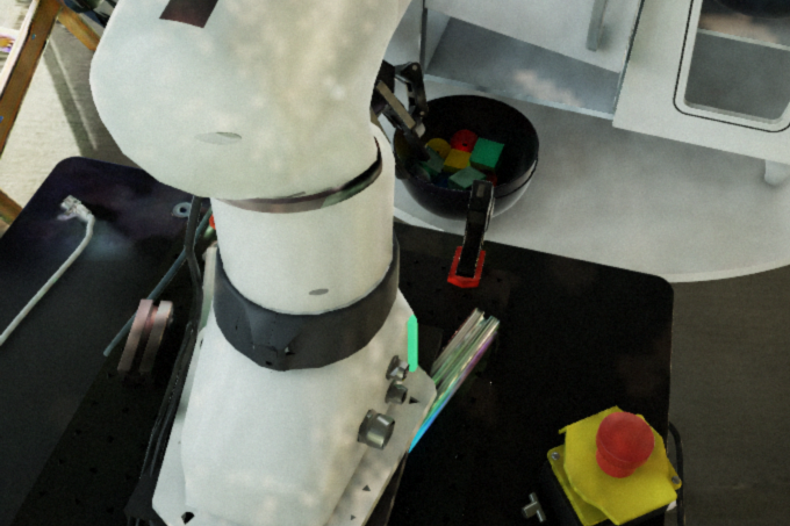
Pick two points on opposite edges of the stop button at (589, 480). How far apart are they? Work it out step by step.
True span ≈ 9.2 cm
Edges: (548, 498), (664, 448)
Span in the image = √((664 − 548)² + (498 − 448)²) = 126 px
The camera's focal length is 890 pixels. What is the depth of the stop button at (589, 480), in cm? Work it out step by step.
Depth = focal length × true span / span in the image = 890 × 9.2 / 126 = 65.0 cm
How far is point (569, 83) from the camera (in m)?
1.12
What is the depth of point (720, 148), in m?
1.07
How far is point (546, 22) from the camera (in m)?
0.97
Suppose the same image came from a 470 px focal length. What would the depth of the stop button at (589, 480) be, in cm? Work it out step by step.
Depth = focal length × true span / span in the image = 470 × 9.2 / 126 = 34.3 cm
